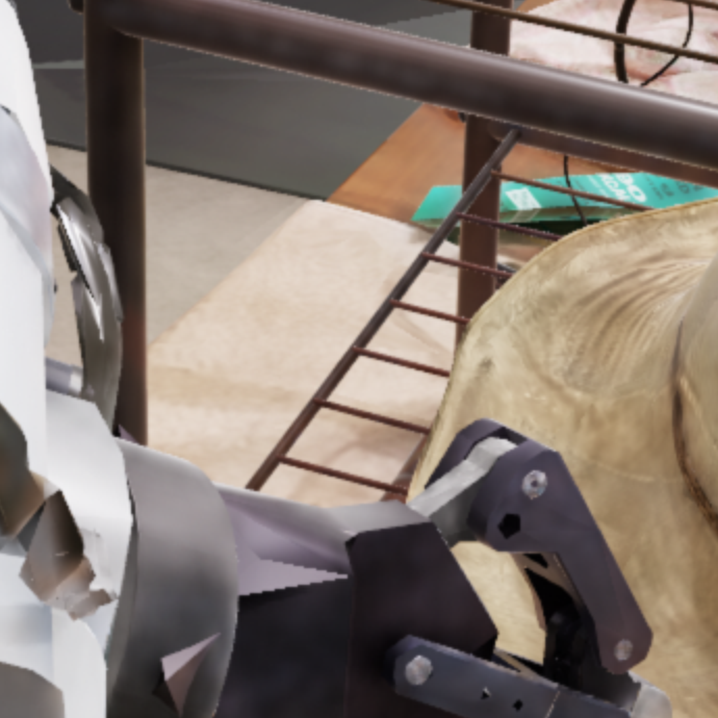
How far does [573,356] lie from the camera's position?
0.743 metres

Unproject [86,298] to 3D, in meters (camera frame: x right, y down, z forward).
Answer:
(-0.057, -0.013, 0.555)

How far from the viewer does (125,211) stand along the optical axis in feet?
2.092

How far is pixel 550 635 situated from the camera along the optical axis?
574 millimetres

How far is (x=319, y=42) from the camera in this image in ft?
1.937

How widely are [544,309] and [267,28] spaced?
0.183 meters

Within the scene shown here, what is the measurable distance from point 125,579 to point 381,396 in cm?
55.1

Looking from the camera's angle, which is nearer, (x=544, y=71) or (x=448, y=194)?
(x=544, y=71)

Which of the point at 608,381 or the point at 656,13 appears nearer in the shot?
the point at 608,381

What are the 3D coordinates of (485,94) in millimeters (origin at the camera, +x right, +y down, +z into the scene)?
(28, -58, 579)

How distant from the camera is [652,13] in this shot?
1284 mm

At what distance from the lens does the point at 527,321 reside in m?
0.747

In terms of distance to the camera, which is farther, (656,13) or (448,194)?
(656,13)

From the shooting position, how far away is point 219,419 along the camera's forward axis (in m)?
1.015

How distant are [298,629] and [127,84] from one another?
170 mm

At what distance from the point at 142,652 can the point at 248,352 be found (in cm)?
57.8

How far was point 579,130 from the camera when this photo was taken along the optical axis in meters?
0.575
